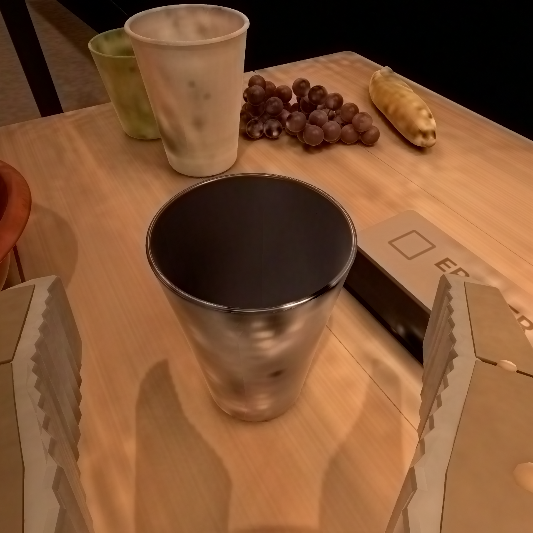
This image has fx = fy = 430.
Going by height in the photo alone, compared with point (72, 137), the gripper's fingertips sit lower.
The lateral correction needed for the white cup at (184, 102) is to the left.
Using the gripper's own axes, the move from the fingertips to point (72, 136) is 18 centimetres left, 2 centimetres down and 31 centimetres forward.
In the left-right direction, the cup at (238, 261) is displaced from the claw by 1 centimetre left.
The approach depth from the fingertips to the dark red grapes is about 30 centimetres.
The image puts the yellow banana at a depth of 39 centimetres.
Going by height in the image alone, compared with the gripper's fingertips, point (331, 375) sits lower.
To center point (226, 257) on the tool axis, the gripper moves 1 centimetre left and 2 centimetres down.
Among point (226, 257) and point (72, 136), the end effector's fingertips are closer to point (226, 257).
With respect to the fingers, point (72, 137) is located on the left.
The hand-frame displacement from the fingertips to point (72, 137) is 18 centimetres left, 2 centimetres down and 30 centimetres forward.
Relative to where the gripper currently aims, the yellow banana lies 13 centimetres right and 1 centimetre up.
